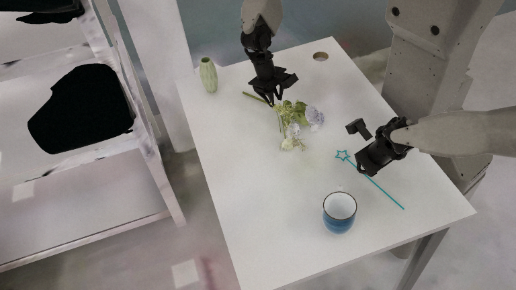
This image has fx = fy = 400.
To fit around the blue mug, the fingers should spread 9.7 cm.
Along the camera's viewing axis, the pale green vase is 129.2 cm out.
